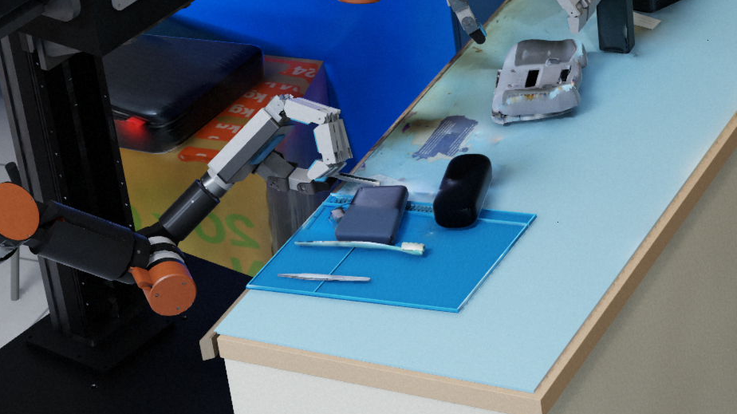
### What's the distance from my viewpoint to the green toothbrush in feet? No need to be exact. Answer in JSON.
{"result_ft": 13}

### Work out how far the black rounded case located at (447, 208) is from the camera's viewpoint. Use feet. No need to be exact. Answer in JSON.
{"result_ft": 13}

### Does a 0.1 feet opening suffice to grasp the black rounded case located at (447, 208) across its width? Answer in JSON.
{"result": false}

